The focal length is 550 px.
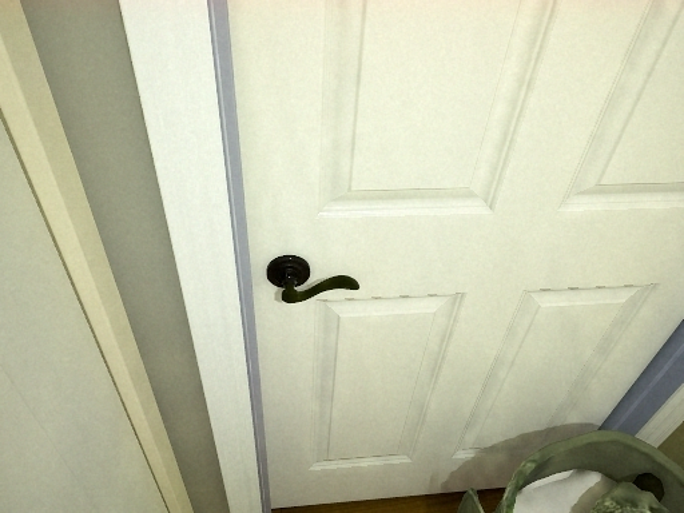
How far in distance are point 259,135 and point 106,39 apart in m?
0.24

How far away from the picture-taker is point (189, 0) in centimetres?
42.3

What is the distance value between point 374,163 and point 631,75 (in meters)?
0.32

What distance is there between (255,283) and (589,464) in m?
0.91

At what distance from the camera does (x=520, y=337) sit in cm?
102.8

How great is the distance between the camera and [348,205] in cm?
76.0

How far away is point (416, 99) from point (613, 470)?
1029 millimetres

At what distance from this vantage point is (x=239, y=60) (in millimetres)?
590

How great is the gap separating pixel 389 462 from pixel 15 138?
1150 mm

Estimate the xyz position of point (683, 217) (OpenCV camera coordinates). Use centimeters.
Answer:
(51.8, -6.0, 83.9)

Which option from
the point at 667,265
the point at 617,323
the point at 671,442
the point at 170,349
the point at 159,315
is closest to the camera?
the point at 159,315

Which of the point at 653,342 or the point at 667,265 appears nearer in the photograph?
the point at 667,265

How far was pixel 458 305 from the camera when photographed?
93.8cm

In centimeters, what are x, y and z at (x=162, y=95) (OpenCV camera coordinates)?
(-15.2, -13.6, 46.8)

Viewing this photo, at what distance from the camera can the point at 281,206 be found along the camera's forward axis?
73.7 cm

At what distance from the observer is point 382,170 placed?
71.4 cm

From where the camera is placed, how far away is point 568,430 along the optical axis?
4.329 feet

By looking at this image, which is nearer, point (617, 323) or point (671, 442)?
point (617, 323)

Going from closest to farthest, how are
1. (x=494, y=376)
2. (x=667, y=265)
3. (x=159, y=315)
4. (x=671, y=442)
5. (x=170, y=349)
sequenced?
(x=159, y=315), (x=170, y=349), (x=667, y=265), (x=494, y=376), (x=671, y=442)

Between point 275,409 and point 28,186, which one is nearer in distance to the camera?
point 28,186

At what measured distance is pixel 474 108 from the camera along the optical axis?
664 mm

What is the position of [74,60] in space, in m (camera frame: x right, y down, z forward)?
(-0.217, -0.159, 0.449)

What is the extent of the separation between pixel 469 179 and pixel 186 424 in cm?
57.1
